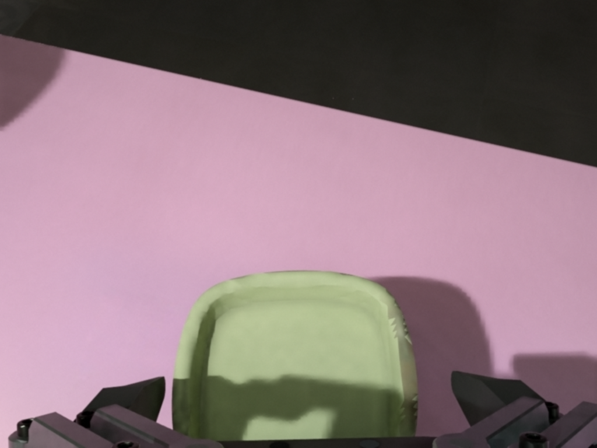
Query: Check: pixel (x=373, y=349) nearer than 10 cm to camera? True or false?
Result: False.
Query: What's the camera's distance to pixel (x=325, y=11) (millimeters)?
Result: 1615 mm.
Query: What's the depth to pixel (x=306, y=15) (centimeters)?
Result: 160.5 cm.
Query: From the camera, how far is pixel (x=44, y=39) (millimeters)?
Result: 1539 mm.
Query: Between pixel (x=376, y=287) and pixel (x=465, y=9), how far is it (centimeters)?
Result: 157.3 cm.
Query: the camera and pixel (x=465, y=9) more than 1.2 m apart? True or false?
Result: True.
